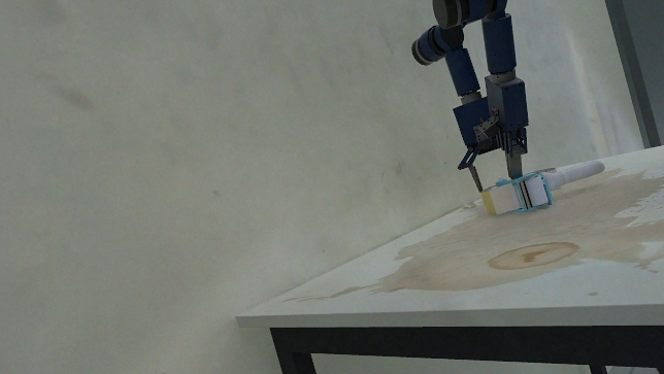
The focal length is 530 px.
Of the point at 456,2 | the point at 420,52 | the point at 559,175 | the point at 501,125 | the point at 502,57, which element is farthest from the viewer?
the point at 420,52

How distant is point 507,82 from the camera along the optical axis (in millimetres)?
909

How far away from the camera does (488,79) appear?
951mm

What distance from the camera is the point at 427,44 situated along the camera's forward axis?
3.646ft

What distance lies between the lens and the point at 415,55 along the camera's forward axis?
1.158 meters

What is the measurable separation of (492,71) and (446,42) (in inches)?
7.73

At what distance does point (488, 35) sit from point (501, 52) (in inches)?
1.39

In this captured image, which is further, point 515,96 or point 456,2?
point 515,96

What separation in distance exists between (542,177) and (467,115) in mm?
191

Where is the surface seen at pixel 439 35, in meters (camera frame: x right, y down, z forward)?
(0.218, -0.306, 1.078)

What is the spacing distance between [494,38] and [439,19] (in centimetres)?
9.7

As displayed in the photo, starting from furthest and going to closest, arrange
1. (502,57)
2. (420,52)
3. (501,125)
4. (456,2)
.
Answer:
(420,52), (501,125), (502,57), (456,2)

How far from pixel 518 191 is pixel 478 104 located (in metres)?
0.196

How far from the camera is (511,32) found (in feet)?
2.893

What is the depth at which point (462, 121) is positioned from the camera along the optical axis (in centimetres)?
108.7

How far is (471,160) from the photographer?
3.587 ft

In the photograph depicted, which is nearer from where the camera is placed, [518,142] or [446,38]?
[518,142]

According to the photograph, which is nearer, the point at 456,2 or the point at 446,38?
the point at 456,2

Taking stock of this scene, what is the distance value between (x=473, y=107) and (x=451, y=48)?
0.128 meters

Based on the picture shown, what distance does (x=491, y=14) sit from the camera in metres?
0.879

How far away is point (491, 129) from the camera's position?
956 mm

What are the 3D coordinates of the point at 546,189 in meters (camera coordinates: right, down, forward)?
(0.403, 0.004, 1.000)

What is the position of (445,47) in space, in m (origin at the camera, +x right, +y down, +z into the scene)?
(0.232, -0.284, 1.089)
